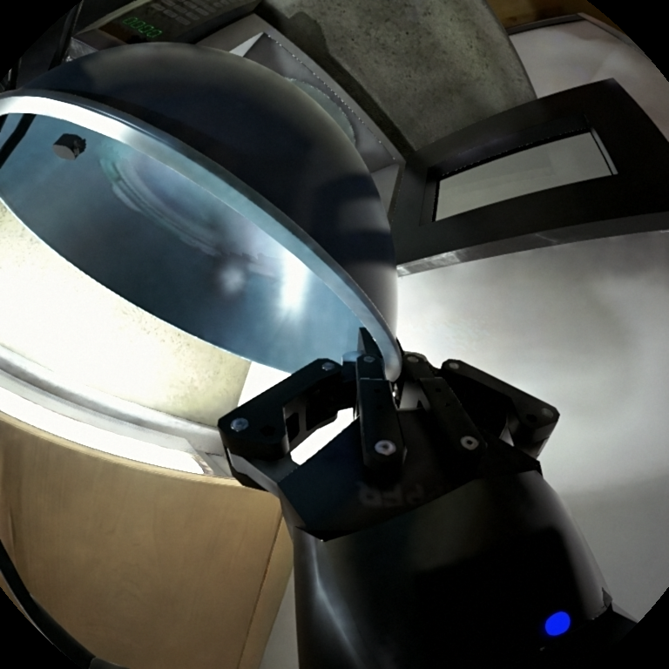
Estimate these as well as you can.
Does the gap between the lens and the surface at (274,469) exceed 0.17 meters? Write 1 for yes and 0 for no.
0
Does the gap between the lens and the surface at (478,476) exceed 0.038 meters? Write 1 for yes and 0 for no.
1
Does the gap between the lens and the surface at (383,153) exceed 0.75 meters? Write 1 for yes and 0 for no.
0
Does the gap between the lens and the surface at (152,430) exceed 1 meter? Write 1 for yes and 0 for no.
0
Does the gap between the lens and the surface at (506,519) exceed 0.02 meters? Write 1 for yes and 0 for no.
1
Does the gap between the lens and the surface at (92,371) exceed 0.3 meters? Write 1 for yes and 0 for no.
1
